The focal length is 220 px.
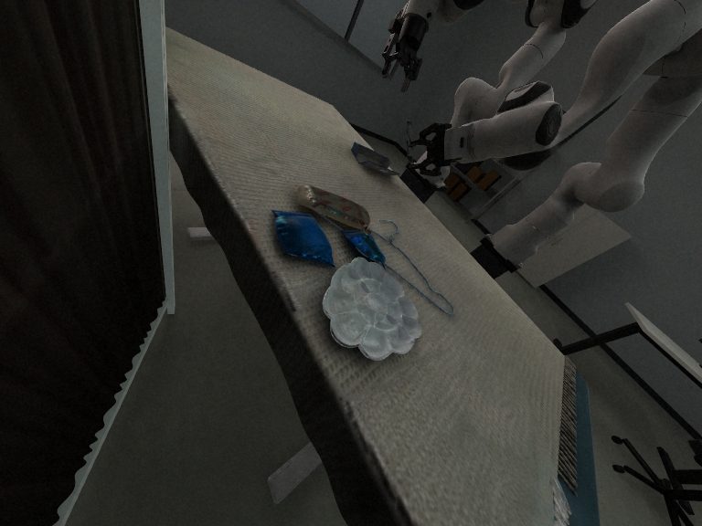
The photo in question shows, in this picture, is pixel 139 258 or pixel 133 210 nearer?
pixel 133 210

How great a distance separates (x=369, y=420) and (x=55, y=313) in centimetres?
41.6

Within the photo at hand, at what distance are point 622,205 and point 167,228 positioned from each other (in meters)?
1.227

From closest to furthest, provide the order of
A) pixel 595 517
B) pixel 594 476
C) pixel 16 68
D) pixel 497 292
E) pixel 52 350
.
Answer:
1. pixel 16 68
2. pixel 52 350
3. pixel 595 517
4. pixel 594 476
5. pixel 497 292

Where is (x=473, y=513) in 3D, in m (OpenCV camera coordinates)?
(0.134, 0.273, 0.236)

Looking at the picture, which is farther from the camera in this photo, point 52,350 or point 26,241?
point 52,350

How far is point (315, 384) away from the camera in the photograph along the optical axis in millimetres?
262

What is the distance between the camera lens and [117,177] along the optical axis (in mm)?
324

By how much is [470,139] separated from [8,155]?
0.667 metres

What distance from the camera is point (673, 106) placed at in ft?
1.761

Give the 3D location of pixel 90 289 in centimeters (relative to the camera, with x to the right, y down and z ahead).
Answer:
(-39.9, 4.1, 33.3)

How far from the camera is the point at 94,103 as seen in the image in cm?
25.0

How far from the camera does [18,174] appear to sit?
0.191 meters

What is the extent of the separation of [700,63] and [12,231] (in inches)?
45.22

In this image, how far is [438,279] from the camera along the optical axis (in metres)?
0.523

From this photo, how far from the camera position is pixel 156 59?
1.007ft

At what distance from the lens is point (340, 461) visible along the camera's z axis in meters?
0.250
